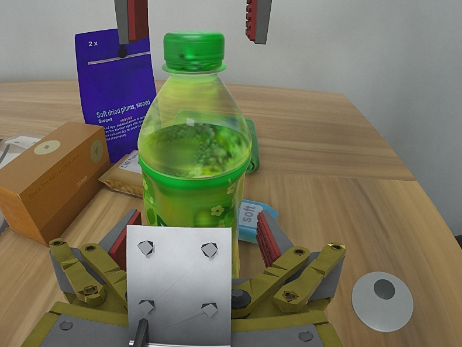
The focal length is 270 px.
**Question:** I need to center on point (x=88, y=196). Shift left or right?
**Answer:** Pretty sure it's left.

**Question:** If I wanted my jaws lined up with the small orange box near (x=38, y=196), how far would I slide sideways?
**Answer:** Around 6.1in left.

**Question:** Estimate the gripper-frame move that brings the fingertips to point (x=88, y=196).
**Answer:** Move 5.5in left, 1.0in down and 4.1in forward.

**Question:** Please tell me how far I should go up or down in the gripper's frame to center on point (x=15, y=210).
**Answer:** Move the gripper 0.5in down.

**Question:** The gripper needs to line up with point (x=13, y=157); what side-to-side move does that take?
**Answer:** 12.9in left, approximately.

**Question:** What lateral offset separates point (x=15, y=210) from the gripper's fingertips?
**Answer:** Around 7.2in left.

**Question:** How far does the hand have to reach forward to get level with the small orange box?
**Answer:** Roughly 0.9in.

